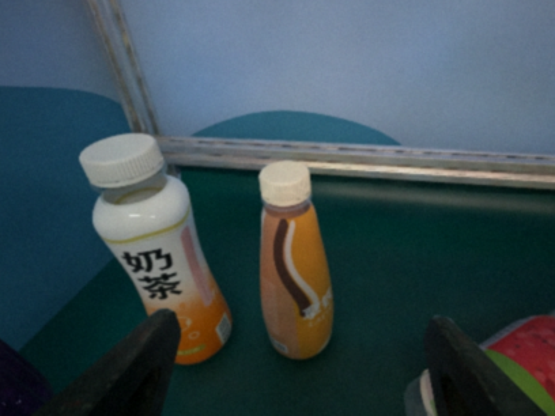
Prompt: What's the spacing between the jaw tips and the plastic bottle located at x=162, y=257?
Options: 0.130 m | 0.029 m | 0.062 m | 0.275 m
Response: 0.130 m

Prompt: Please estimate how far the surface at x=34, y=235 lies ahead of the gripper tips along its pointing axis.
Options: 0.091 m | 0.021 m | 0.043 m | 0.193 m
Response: 0.193 m

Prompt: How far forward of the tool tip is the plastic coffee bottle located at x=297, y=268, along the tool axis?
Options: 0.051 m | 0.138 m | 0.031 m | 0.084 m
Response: 0.084 m

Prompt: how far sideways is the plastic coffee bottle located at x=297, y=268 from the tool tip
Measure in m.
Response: Left 0.006 m.

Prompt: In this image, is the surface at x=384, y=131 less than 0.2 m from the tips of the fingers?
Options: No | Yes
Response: No

